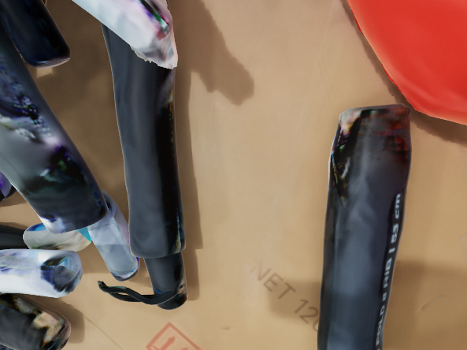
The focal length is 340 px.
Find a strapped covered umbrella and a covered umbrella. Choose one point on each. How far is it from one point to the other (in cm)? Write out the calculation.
Strapped covered umbrella: at (137, 129), depth ≈ 25.9 cm
Covered umbrella: at (352, 276), depth ≈ 26.0 cm
Offset across the image ≈ 20.1 cm
Depth offset = 26.0 − 25.9 = 0.1 cm
Straight-line distance = √(offset across the image² + depth offset²) = √(20.1² + 0.1²) = 20.1 cm
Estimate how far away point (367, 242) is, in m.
0.25
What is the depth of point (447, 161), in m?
0.27
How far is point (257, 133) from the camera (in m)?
0.29
